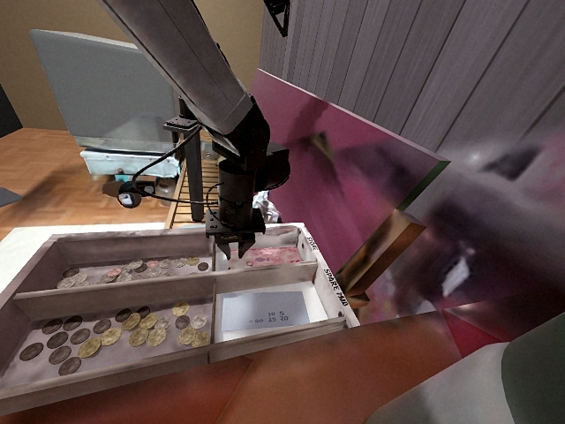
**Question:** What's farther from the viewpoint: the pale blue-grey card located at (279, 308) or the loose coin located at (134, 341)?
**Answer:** Of the pale blue-grey card located at (279, 308) and the loose coin located at (134, 341), the camera is farther from the pale blue-grey card.

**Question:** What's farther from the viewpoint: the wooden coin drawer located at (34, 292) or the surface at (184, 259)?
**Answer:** Of the wooden coin drawer located at (34, 292) and the surface at (184, 259), the camera is farther from the surface at (184, 259).

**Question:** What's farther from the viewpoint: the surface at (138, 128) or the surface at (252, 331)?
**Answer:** Of the surface at (138, 128) and the surface at (252, 331), the camera is farther from the surface at (138, 128).

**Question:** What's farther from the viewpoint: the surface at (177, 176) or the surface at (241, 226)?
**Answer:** Of the surface at (177, 176) and the surface at (241, 226), the camera is farther from the surface at (177, 176).

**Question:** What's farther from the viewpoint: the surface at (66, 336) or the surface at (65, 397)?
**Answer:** Of the surface at (66, 336) and the surface at (65, 397), the camera is farther from the surface at (66, 336).

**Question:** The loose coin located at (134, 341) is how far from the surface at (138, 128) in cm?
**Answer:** distance from the surface at (138, 128) to the loose coin located at (134, 341) is roughly 137.2 cm

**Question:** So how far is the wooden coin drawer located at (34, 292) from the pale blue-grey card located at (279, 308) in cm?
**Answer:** In the real scene, the wooden coin drawer located at (34, 292) and the pale blue-grey card located at (279, 308) are separated by 34.4 cm, point to point.

